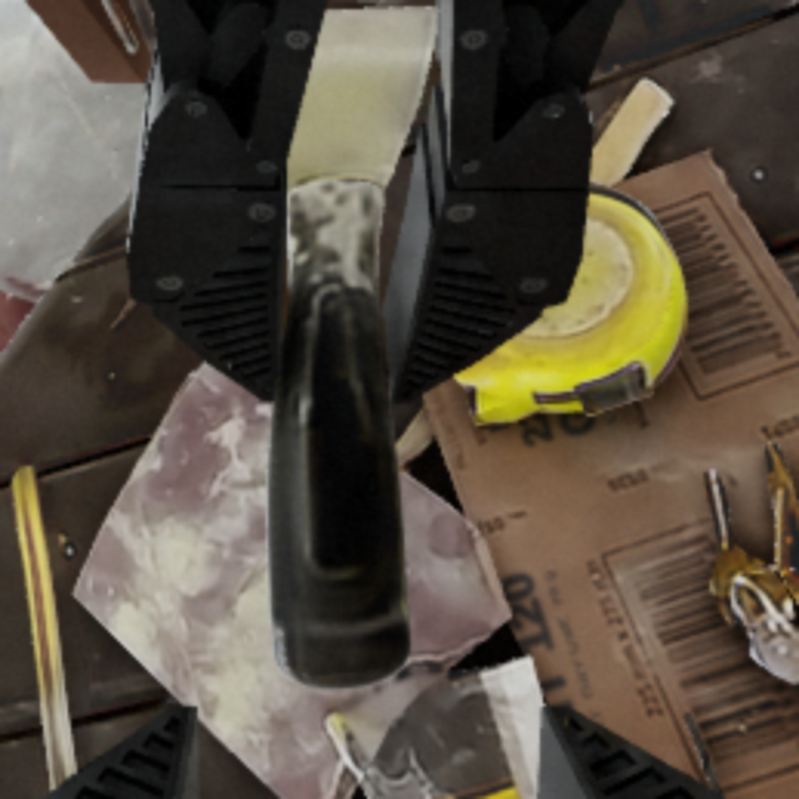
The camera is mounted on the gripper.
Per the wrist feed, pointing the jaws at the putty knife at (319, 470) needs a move up.
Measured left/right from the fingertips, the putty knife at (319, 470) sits 0.5cm left.
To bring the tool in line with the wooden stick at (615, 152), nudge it right.
